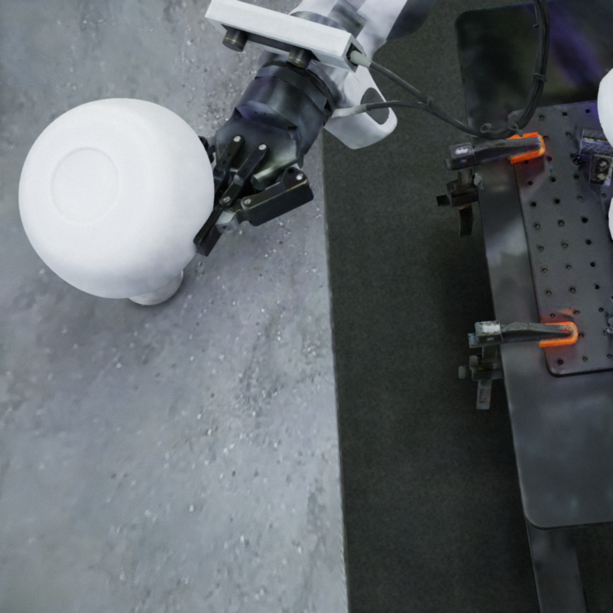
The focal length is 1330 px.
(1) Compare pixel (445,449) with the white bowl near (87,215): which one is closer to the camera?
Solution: white bowl near (87,215)
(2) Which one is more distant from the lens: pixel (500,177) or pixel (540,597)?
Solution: pixel (540,597)
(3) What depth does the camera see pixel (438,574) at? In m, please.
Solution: 2.16
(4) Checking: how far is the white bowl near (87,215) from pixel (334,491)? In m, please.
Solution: 0.36
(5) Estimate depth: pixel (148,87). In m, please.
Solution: 1.41
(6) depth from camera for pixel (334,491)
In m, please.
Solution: 1.24
